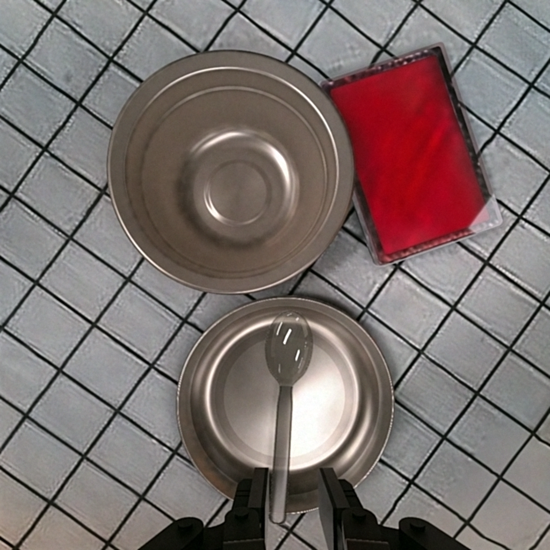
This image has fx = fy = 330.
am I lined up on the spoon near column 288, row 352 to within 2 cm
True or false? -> False
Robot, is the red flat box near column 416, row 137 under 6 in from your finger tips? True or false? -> False
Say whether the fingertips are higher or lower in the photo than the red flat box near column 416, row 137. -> The fingertips are lower in the photo.
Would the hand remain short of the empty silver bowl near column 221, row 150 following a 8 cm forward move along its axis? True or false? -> False
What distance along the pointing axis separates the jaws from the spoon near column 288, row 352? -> The forward offset of the spoon near column 288, row 352 from the gripper's fingertips along the gripper's pointing direction is 6.4 cm.
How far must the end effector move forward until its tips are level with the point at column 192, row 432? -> The approach-axis offset between the TCP and the point at column 192, row 432 is 6.4 cm.
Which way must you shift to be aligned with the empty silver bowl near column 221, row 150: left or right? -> From the hand's current position, the empty silver bowl near column 221, row 150 is to the left.
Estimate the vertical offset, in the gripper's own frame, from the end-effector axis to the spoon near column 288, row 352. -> The up/down move of the end effector in its own frame that lines it up with the spoon near column 288, row 352 is 5.8 cm up.
